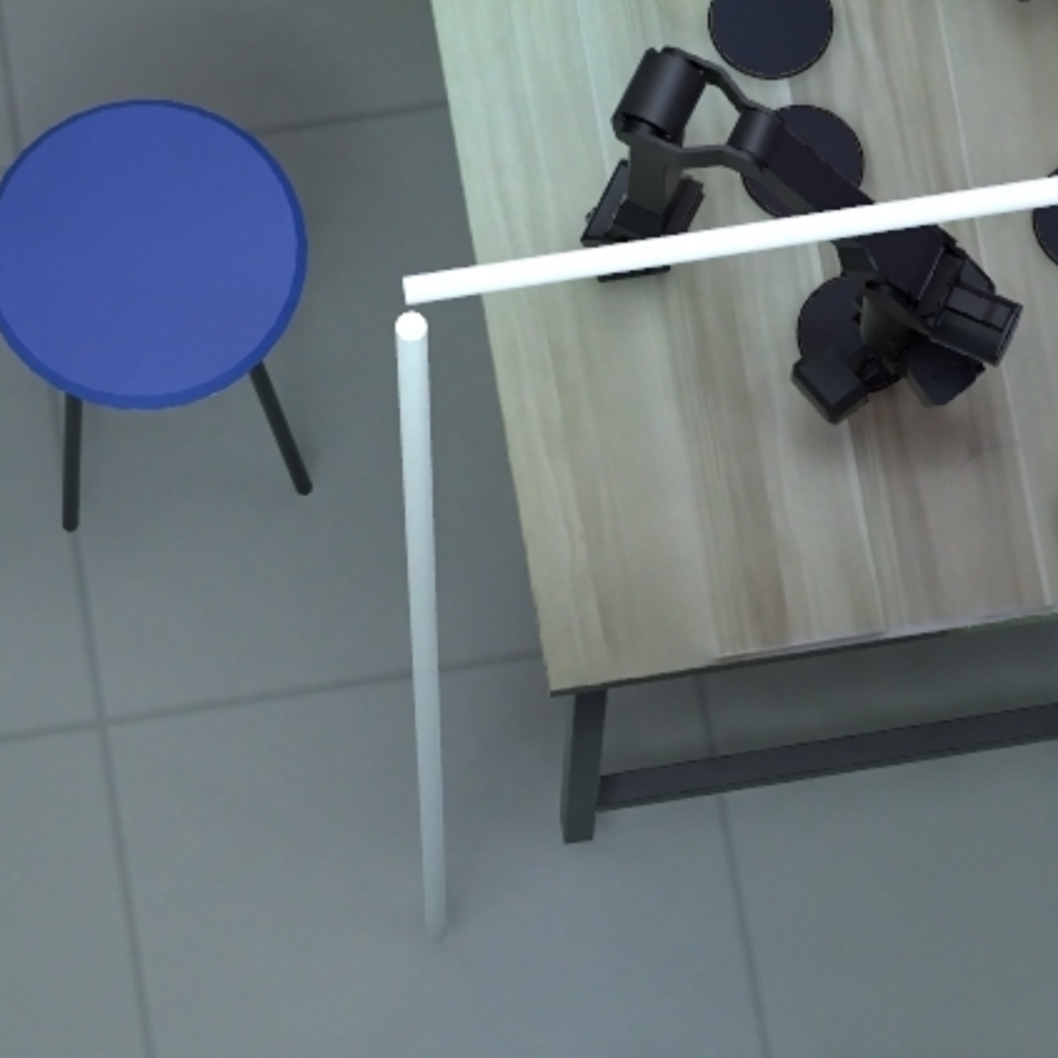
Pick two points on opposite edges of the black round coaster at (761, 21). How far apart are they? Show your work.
Physical size ≈ 11.1 cm
Opposite edges: (708, 21), (832, 21)
Size in pixels = 832 - 708 = 124 px
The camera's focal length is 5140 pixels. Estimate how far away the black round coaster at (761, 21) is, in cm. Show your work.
Depth = focal length * physical size / size in pixels = 5140 * 11.1 / 124 = 460.1 cm
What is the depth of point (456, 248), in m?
5.306
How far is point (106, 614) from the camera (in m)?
5.193
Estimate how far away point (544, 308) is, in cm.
450.8
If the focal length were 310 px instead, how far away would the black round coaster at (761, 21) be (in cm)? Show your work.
Depth = focal length * physical size / size in pixels = 310 * 11.1 / 124 = 27.8 cm
